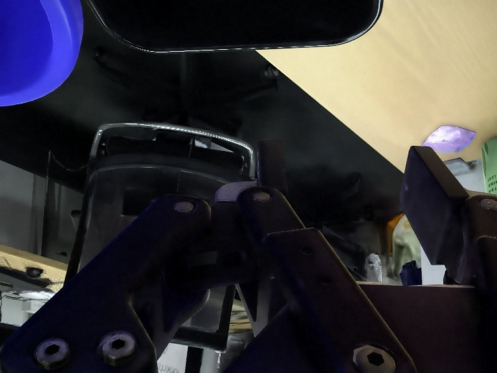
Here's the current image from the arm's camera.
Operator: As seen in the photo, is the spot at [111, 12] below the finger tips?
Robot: No.
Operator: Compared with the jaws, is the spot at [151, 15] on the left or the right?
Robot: Relative to my fingers, the spot at [151, 15] is on my left.
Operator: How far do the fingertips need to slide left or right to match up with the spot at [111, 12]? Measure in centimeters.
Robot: The left/right displacement of the spot at [111, 12] relative to the tool tip is 13.0 cm left.
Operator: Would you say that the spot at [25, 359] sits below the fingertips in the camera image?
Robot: Yes.
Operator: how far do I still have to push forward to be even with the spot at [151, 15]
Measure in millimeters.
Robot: The approach-axis offset between the TCP and the spot at [151, 15] is 248 mm.
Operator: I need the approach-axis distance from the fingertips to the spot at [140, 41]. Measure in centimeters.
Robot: Looking down the gripper's axis, the fingertips are behind the spot at [140, 41] by 22.8 cm.
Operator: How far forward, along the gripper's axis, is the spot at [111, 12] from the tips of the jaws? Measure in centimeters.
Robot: Counting only the direction the gripper points, the spot at [111, 12] is ahead of the jaw tips by 22.2 cm.
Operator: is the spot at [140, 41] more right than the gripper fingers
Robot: no
